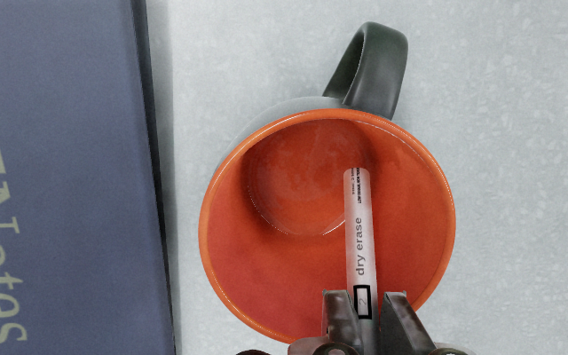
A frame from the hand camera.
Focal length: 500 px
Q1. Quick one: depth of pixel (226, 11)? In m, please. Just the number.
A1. 0.230

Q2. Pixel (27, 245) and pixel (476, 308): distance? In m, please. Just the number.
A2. 0.238

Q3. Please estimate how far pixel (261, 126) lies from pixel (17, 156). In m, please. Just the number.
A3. 0.124

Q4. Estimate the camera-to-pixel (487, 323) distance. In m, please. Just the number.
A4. 0.285

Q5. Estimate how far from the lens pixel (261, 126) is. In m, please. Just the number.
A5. 0.162

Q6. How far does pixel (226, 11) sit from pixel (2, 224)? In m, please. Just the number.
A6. 0.144

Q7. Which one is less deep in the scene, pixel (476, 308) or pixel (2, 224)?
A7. pixel (2, 224)

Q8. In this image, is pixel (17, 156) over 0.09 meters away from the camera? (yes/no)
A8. Yes

